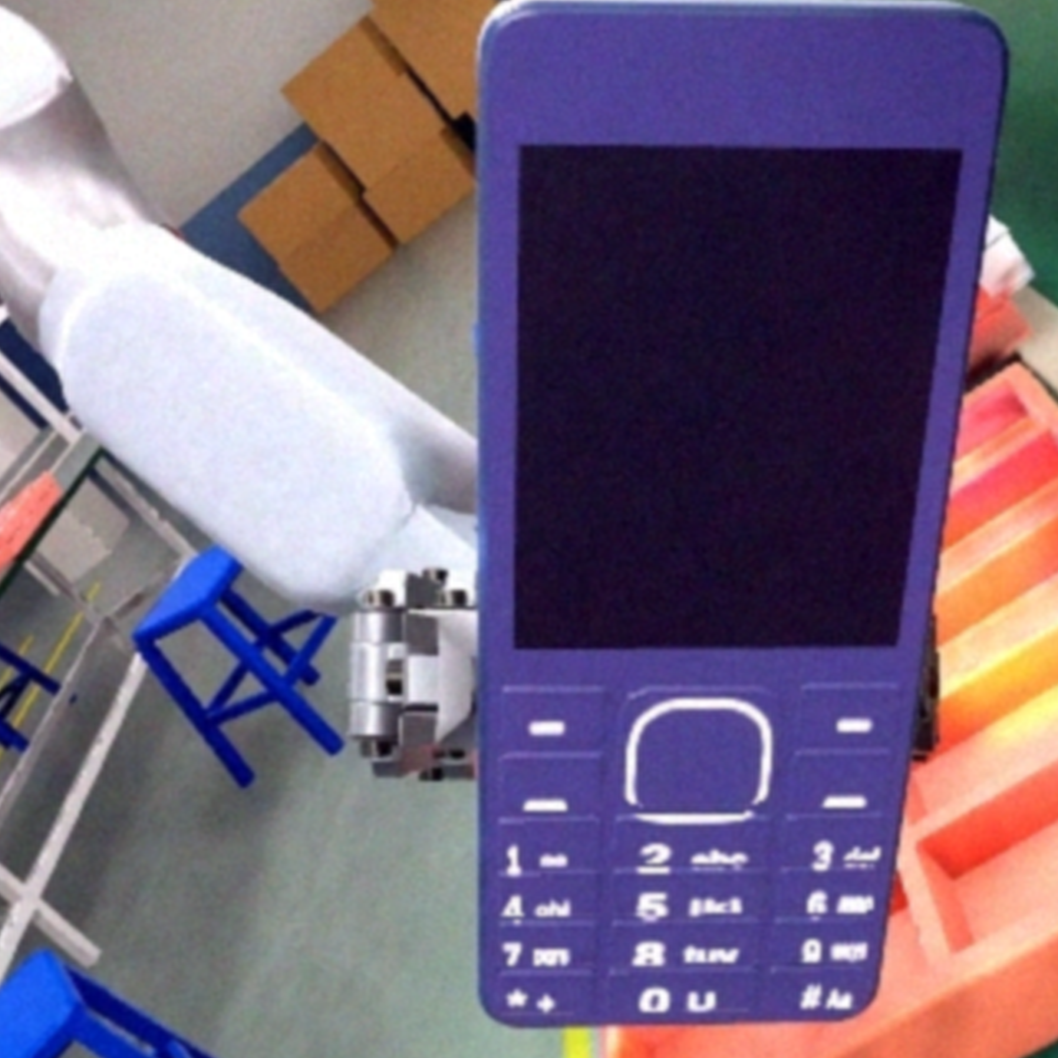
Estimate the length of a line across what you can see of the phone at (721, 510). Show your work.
Physical span ≈ 5.4 cm
Edges: (478, 510), (948, 510)
Span in pixels = 948 − 478 = 470 px
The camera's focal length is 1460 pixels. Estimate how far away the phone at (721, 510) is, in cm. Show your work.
Distance = focal length × physical span ÷ span in pixels = 1460 × 5.4 ÷ 470 = 16.8 cm
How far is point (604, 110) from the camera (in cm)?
14.9
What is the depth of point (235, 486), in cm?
48.6
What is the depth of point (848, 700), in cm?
17.8
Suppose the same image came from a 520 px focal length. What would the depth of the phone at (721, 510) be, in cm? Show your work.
Distance = focal length × physical span ÷ span in pixels = 520 × 5.4 ÷ 470 = 6.0 cm
